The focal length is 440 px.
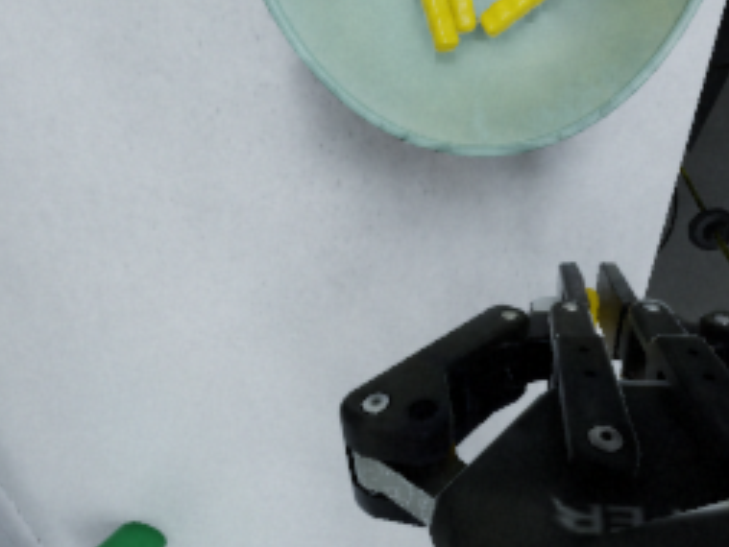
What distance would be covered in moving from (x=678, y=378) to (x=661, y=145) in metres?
0.202

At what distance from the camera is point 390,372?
101 millimetres

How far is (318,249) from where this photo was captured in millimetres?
331

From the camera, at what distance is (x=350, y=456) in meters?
0.099

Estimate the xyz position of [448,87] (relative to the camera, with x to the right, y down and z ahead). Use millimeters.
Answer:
(47, -91, 214)

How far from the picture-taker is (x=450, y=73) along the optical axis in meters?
0.220

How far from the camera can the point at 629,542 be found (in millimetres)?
36

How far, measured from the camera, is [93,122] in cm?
34.5

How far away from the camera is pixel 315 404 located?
15.91 inches

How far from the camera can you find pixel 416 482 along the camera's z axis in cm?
8.2

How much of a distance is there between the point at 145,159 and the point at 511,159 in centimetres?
23.7

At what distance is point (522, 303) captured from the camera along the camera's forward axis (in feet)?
0.957

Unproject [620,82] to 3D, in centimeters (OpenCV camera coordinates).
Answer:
(10.1, -7.4, 14.8)

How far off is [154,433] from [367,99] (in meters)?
0.412

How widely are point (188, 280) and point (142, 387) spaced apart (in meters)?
0.134

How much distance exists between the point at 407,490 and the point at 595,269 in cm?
23.5

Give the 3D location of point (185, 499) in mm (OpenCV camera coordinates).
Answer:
(-160, 236, 528)
